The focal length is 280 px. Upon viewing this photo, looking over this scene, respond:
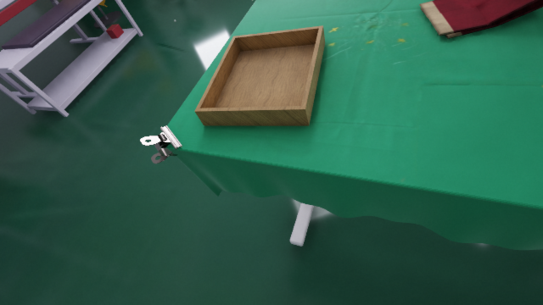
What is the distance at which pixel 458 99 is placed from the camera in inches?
16.41

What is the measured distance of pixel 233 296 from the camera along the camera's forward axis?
0.995m

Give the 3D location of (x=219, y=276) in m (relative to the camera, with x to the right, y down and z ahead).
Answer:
(-0.198, 0.472, 1.051)

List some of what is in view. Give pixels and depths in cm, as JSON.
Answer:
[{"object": "silver bulldog clip", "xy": [165, 135], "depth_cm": 52.4}, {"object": "box", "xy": [264, 69], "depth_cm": 57.9}]

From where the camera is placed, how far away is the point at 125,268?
1.170 metres

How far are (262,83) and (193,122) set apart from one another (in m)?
0.156

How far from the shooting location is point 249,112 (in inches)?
18.33

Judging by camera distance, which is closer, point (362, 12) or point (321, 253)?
point (362, 12)

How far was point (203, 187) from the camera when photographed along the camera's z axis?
132.5cm

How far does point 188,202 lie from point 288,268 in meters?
0.567

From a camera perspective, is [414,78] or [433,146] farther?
[414,78]

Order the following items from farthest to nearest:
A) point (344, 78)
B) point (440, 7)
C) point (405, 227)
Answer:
point (405, 227) → point (440, 7) → point (344, 78)

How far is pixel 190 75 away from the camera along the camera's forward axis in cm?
195.0

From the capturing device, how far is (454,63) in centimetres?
46.2

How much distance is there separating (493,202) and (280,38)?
47.4cm

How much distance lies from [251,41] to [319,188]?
36.9 cm

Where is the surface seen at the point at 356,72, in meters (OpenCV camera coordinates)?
(0.157, -0.148, 0.509)

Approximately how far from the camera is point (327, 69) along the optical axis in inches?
21.07
